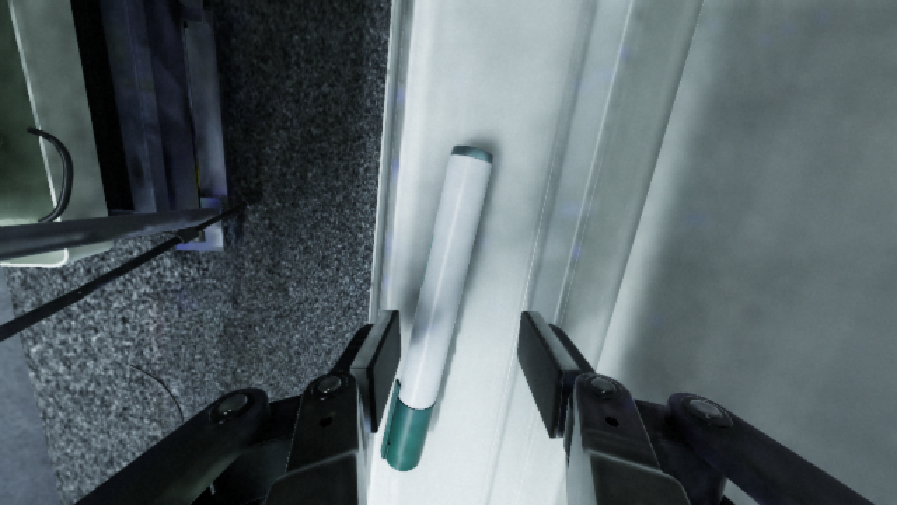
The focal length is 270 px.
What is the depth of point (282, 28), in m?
0.609
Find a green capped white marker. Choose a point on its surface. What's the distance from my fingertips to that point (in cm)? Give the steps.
Where the fingertips would meet: at (459, 330), depth ~ 11.1 cm
Green capped white marker: at (446, 288), depth ~ 10.4 cm
Ahead = object depth - fingertip depth = 10.4 - 11.1 = -0.7 cm
Right of the fingertips ~ -0.5 cm
Down from the fingertips ~ -1.8 cm
Straight-line distance = sqrt(ahead**2 + right**2 + down**2) = sqrt((-0.7)**2 + (-0.5)**2 + (-1.8)**2) = 2.0 cm
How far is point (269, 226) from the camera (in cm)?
70.5
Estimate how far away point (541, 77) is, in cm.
10.9
